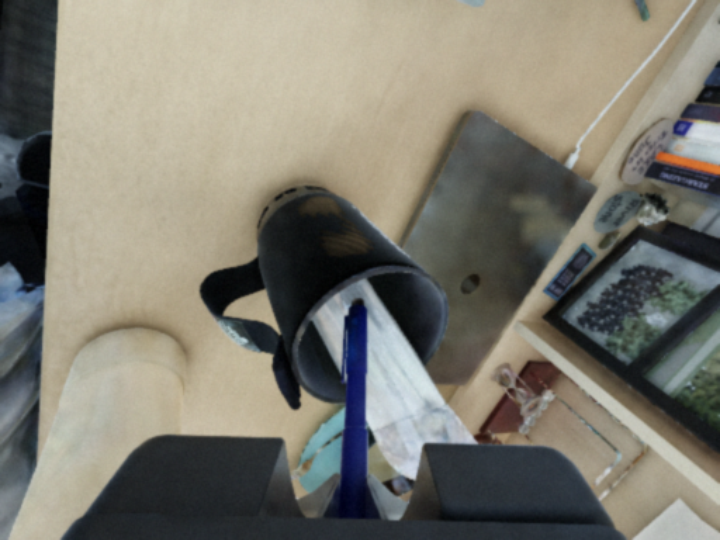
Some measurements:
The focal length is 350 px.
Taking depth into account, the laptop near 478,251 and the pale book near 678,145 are 30.3 cm apart.
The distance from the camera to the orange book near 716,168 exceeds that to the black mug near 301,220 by 16.7 cm.
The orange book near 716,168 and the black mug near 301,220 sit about 50.4 cm from each other.
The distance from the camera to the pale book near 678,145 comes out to 45.2 cm.
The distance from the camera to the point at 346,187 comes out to 34.4 cm.
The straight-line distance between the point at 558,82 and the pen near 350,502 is 44.3 cm.
